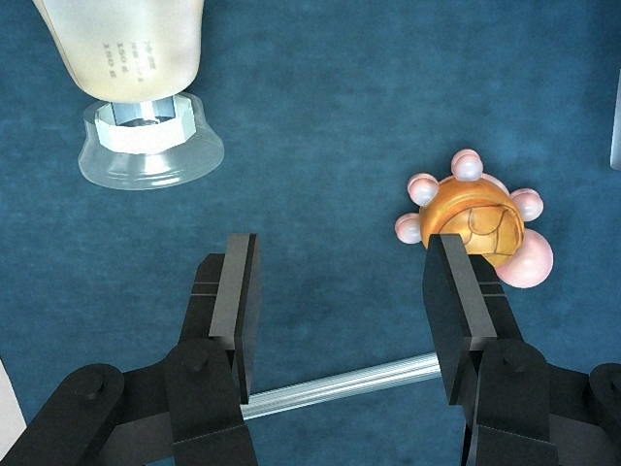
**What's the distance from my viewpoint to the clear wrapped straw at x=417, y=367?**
around 350 mm

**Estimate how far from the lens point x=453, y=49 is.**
around 254 mm

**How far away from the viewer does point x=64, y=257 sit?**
around 306 mm

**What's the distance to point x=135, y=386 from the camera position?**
around 113 mm

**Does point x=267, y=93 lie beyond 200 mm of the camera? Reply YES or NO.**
YES

